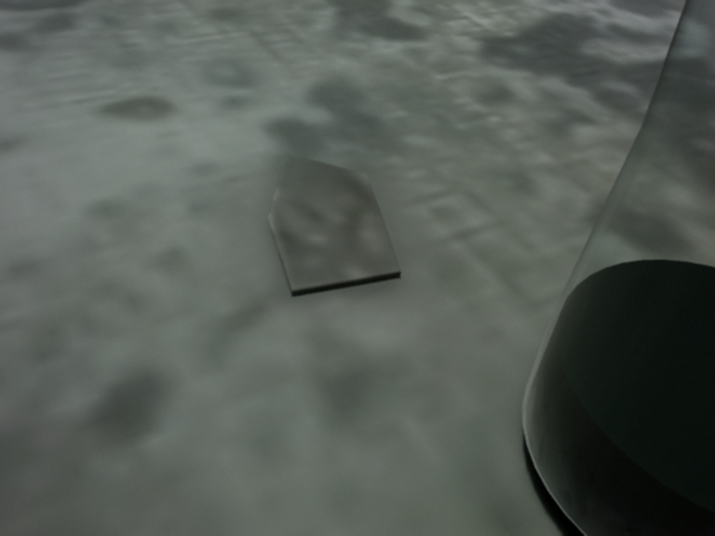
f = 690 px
- What's the camera's distance to the spot at pixel (317, 271)? Use a full sentence.
- The spot at pixel (317, 271) sits 0.203 m from the camera.
- How far apart, point to point, are the spot at pixel (317, 271) and the flat scrap located at (339, 221)? Use a full sentence.
- The spot at pixel (317, 271) and the flat scrap located at (339, 221) are 0.025 m apart.
- How far back from the lens is the spot at pixel (323, 253)? Use a full sentence.
- Measured from the camera, the spot at pixel (323, 253) is 0.209 m away.
- Compute the depth of the flat scrap located at (339, 221) in camera coordinates. Use a full sentence.
- Measured from the camera, the flat scrap located at (339, 221) is 0.222 m away.
- What's the range from the camera to the spot at pixel (341, 209)? Use a full sentence.
- The camera sees the spot at pixel (341, 209) at a depth of 0.227 m.
